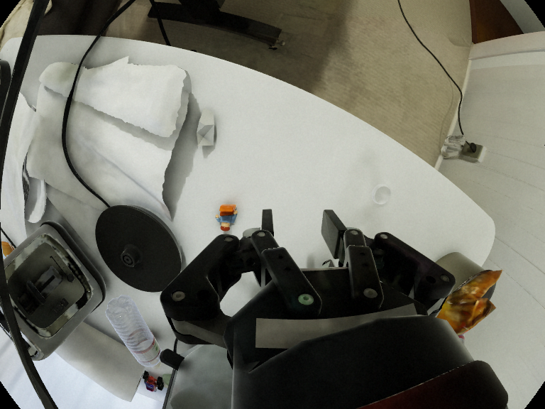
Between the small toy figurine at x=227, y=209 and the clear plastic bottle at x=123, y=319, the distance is 25.7 cm.
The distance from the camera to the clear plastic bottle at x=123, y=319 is 26.7 cm.
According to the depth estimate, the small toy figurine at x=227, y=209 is 24.8 cm from the camera.
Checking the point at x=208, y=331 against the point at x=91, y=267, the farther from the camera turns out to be the point at x=91, y=267.
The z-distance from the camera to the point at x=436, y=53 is 78.0 cm.
